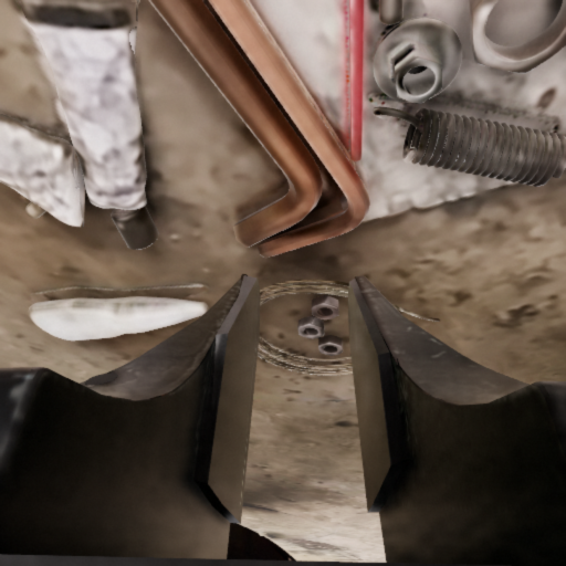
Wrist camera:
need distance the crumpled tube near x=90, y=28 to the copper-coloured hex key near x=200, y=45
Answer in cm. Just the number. 4
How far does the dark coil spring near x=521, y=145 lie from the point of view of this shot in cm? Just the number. 14
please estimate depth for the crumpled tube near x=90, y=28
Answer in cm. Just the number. 14
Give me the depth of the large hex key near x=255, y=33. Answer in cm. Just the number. 12
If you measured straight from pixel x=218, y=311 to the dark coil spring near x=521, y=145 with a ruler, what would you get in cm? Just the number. 10
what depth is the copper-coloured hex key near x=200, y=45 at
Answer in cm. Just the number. 13
